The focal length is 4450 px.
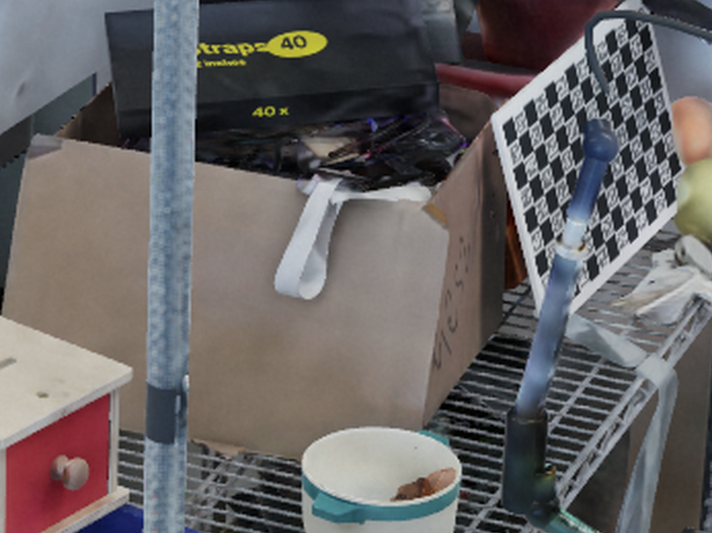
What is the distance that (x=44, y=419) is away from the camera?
123.49 inches

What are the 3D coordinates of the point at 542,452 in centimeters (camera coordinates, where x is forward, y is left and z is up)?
(283.6, -11.9, -11.8)

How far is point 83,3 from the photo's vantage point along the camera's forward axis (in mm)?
4005

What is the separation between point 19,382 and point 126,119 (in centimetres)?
51.3

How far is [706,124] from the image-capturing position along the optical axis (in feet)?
12.994

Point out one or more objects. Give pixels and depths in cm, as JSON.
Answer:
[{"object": "black box", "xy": [321, 56], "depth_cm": 370.1}]

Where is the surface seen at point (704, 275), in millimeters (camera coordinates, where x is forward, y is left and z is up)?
(3940, -309, -8)

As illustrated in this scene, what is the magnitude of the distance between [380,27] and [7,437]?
753mm

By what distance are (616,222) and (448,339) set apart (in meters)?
0.246

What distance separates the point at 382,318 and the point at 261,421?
0.434 feet

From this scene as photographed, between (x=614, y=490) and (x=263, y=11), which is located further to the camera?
(x=614, y=490)

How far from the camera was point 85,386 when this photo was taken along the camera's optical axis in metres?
3.181

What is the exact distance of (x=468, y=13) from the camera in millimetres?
3894

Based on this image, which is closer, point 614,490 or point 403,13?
point 403,13

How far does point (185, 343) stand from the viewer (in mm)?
2718

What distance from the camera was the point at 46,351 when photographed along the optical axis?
3.227 metres

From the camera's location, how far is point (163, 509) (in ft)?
9.060
